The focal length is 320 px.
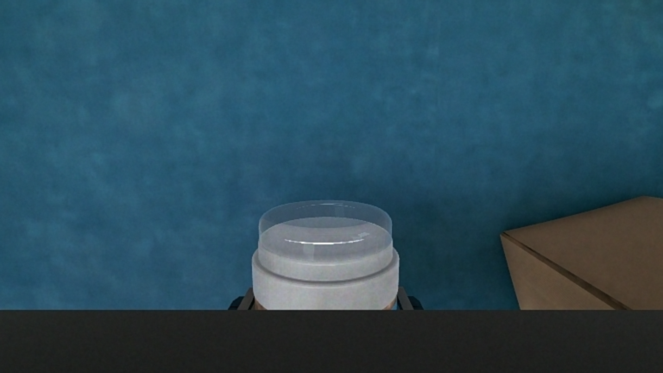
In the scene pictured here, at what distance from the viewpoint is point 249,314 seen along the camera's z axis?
0.083ft

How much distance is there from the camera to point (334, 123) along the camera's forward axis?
26.2 cm

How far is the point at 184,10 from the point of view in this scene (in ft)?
0.815

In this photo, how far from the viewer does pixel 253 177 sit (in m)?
0.270

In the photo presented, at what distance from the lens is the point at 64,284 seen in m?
0.287

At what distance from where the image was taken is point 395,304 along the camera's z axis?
0.493 feet

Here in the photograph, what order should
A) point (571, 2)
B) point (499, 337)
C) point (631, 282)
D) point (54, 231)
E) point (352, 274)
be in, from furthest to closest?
1. point (54, 231)
2. point (571, 2)
3. point (631, 282)
4. point (352, 274)
5. point (499, 337)

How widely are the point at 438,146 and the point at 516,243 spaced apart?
0.098m

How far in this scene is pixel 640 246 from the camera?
0.198m

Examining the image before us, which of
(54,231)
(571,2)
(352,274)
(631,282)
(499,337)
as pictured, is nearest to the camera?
(499,337)

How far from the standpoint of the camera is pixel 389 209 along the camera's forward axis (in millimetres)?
274

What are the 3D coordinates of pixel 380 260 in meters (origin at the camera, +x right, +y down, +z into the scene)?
(0.021, 0.032, 0.137)

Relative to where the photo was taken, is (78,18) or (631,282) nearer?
(631,282)

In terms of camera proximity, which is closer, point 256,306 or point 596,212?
point 256,306

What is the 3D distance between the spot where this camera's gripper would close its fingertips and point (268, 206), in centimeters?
11.9

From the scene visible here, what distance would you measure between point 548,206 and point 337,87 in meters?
0.207

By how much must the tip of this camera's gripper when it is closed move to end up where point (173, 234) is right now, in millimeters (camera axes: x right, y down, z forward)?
(-136, -23, 100)

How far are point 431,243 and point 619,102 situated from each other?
190mm

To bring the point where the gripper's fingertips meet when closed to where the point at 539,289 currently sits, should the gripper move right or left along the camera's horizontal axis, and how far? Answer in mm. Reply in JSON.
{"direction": "right", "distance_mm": 157}

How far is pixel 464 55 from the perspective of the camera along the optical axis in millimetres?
253

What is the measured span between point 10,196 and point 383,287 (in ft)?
1.085

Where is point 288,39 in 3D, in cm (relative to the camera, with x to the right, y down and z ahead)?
(-3.4, -11.7, 25.1)

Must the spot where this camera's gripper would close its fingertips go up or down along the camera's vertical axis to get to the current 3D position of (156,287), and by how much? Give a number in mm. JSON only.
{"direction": "down", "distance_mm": 26}

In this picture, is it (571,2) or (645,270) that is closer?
(645,270)

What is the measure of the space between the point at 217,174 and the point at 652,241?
309 mm

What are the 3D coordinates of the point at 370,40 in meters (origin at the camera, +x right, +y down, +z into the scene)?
(0.031, -0.116, 0.251)

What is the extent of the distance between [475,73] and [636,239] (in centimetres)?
15.8
